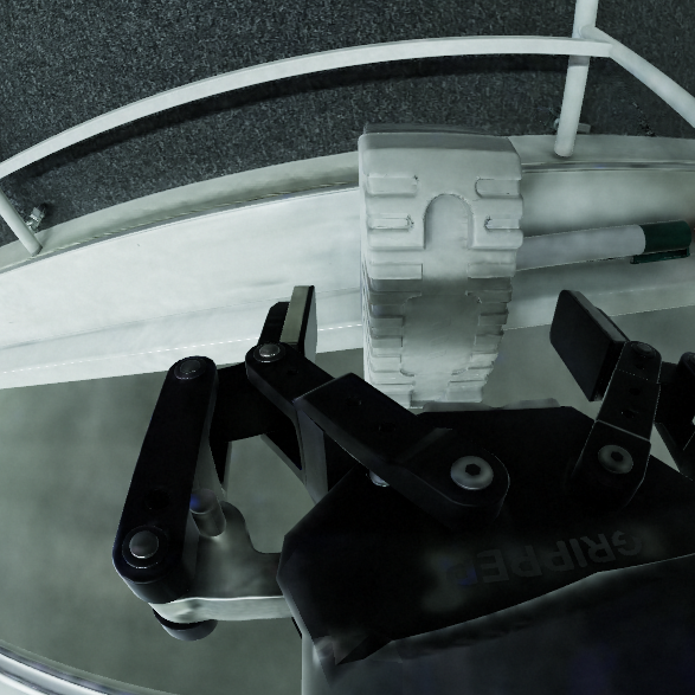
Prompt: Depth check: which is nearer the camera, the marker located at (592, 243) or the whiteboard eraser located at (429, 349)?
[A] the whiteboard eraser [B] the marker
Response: A

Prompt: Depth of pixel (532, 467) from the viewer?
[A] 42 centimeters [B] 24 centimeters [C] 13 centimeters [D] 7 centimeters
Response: D

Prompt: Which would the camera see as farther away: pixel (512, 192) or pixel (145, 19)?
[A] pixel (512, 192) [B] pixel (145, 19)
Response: B

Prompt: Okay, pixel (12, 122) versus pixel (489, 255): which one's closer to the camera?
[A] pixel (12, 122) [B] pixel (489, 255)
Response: B

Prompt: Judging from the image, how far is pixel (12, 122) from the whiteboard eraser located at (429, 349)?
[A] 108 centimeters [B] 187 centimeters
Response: A

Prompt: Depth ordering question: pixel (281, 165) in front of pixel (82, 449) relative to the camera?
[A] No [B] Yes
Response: A

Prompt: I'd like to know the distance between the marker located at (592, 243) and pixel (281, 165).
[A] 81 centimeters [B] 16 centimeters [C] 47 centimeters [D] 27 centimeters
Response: A

